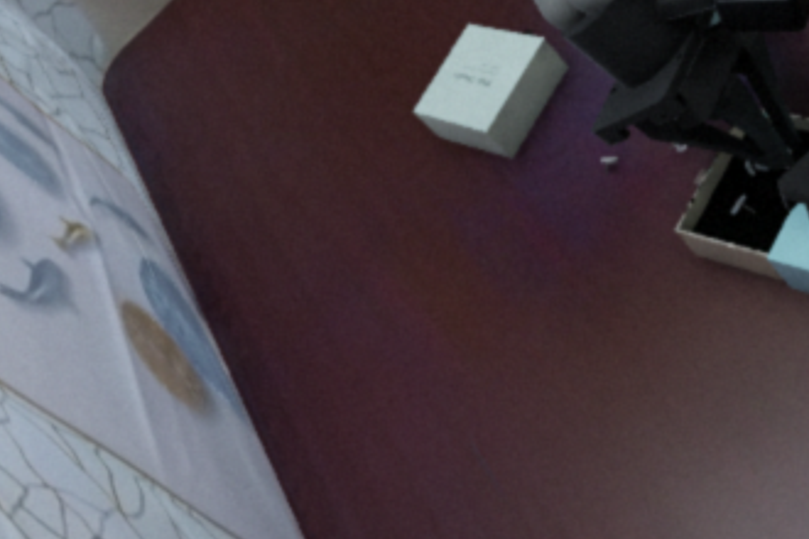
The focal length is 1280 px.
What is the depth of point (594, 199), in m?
0.83
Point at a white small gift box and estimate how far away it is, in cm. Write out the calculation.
Pixel: (508, 84)
Opposite edges: (459, 141), (527, 29)
Span in the image = √((527 - 459)² + (141 - 29)²) = 131 px
True span ≈ 9.8 cm
Depth = focal length × true span / span in the image = 1280 × 9.8 / 131 = 95.8 cm
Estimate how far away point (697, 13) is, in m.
0.67
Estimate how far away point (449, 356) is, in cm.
83.5
